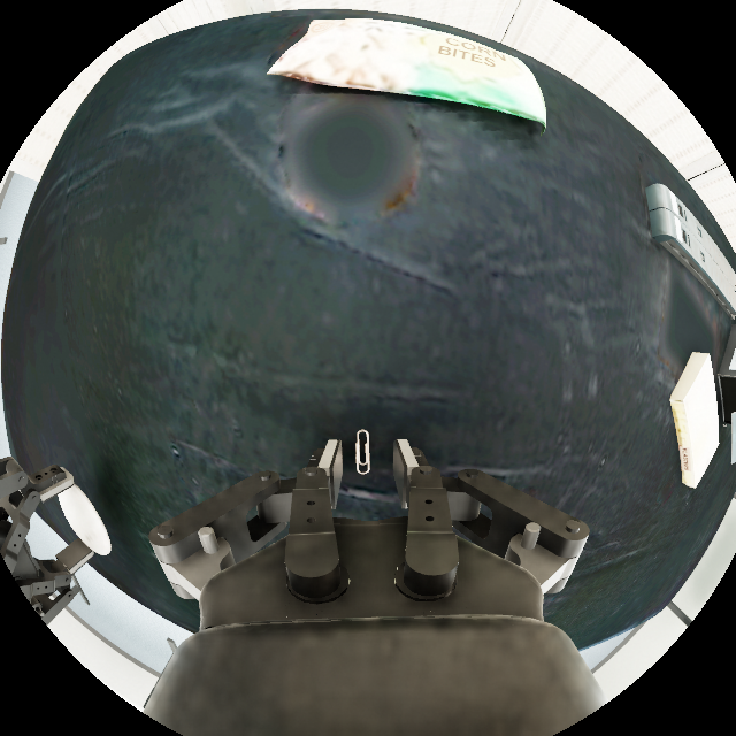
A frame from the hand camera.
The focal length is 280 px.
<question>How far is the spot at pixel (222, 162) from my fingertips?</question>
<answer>About 8.5 in.</answer>
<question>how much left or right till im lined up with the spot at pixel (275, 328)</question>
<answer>2.0 in to the left.</answer>
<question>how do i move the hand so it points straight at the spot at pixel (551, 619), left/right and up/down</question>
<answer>8.4 in to the right, then 9.6 in down.</answer>
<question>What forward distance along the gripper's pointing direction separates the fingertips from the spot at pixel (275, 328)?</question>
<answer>About 0.6 in.</answer>
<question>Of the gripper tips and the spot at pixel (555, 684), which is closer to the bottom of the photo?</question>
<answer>The spot at pixel (555, 684).</answer>
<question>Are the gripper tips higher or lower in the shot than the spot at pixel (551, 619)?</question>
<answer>Higher.</answer>
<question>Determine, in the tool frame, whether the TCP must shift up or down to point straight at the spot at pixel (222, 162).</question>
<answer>Up.</answer>
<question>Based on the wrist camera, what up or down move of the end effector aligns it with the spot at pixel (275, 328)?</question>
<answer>2.8 in up.</answer>
